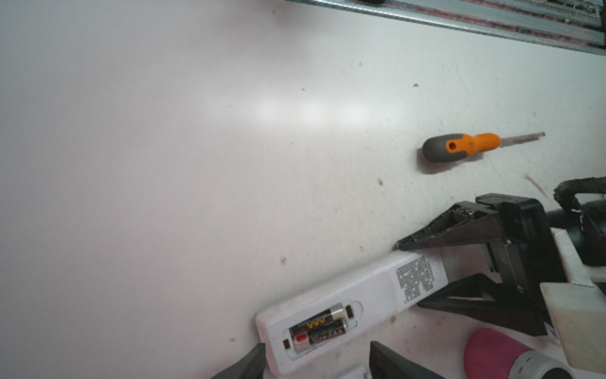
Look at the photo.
gripper pushed 8 centimeters where it points... still short of the white remote control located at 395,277? (yes/no)
no

What is the full left/right, up/down, forward/back move of the jaws toward point 71,205?
17.7 centimeters to the left, 9.9 centimeters up and 0.9 centimeters forward

Can you tell me the distance from the gripper's fingers to point 392,264?
9.7 centimeters

how far forward along the tool axis is point 25,54 relative to the finger tips
0.7 centimeters

Estimate how far the white remote control sits to the left or right of the gripper tips.
7.3 centimeters to the right

Tell me the sideways distance I'd have to cover to line up with point 25,54.
21.1 centimeters to the left

